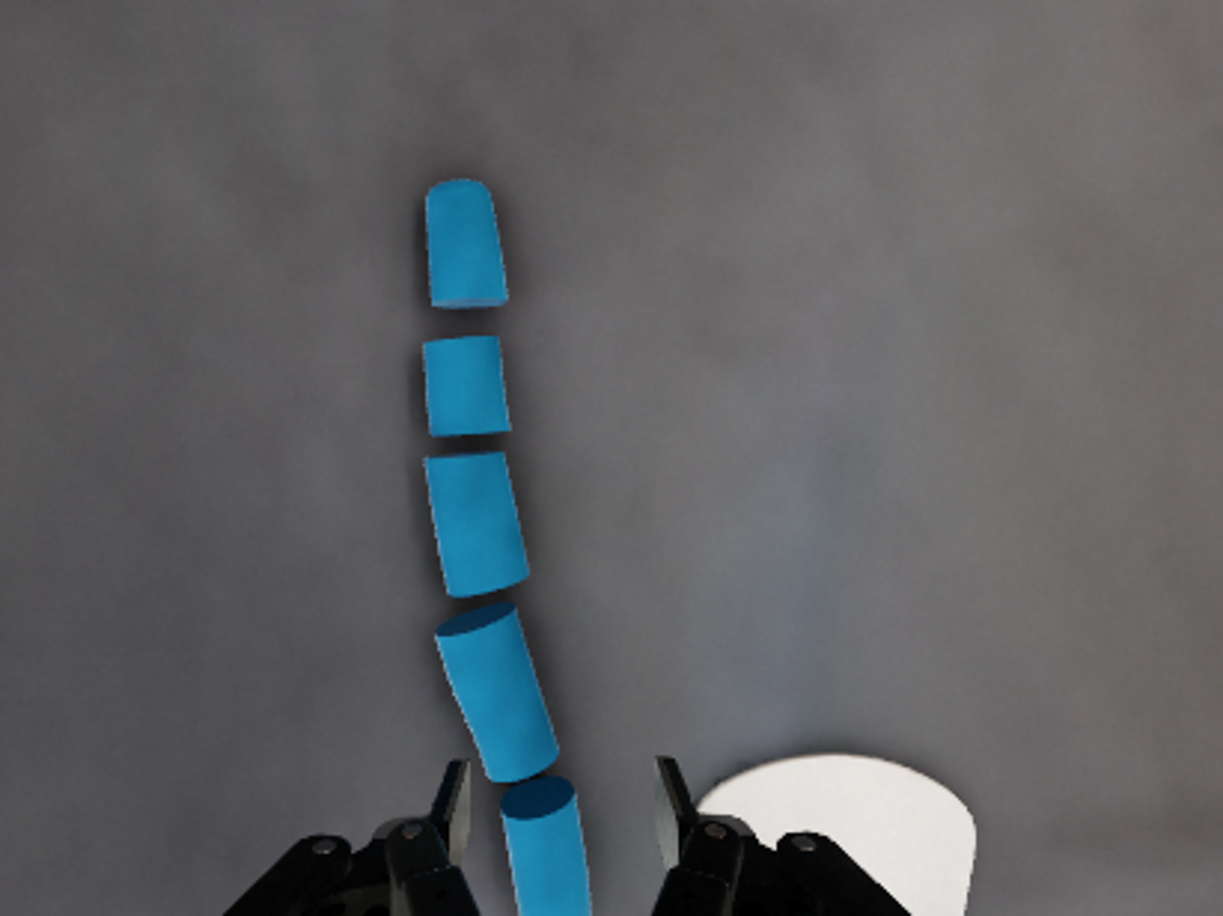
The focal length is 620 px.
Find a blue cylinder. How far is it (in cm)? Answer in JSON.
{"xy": [522, 807], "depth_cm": 23.1}
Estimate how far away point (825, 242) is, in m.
0.242
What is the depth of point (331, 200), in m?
0.229
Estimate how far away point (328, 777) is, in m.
0.242
